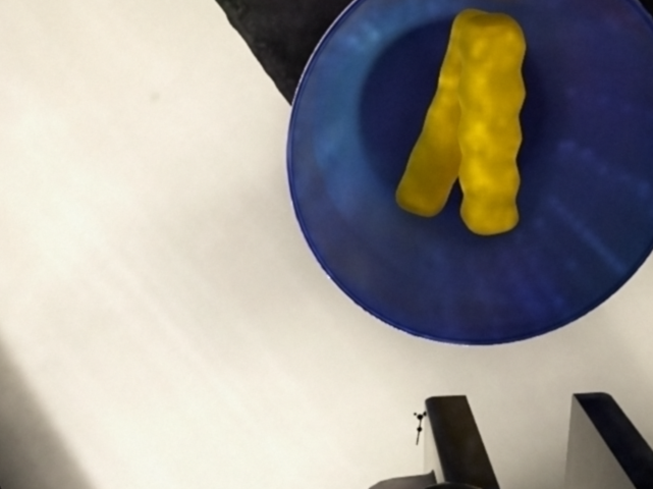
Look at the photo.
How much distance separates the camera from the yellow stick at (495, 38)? About 21.3 centimetres
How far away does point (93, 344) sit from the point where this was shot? About 28.7 centimetres
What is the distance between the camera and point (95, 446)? About 29.5 centimetres
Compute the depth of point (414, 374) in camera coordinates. About 28.6 centimetres
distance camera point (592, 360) About 28.4 centimetres
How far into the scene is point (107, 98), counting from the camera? About 26.9 centimetres
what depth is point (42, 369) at About 28.9 centimetres
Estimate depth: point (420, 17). About 25.2 centimetres
